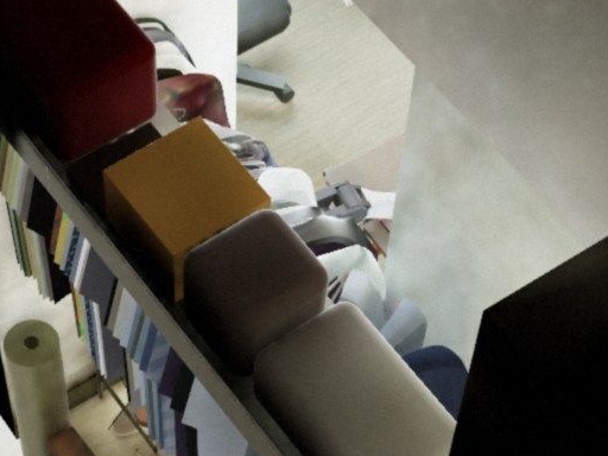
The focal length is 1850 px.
Now determine: the rolled mat at (29, 381) or the surface at (10, 58), which is farther from the camera?
The rolled mat at (29, 381).
By what amount is the surface at (242, 71) deeper than the surface at (318, 342)? In centimeters, please.
Approximately 261 centimeters.
Would you say the surface at (260, 251) or the surface at (358, 93) is farther from the camera?
The surface at (358, 93).
From this vantage point, how far off is the surface at (207, 215)? In centimeters, please.
Approximately 330 centimeters.
For this image, is the surface at (564, 25) less than 200 centimeters away from the camera?
No.
The rolled mat at (29, 381) from the surface at (242, 71), distance? In centimeters, please.
Approximately 152 centimeters.
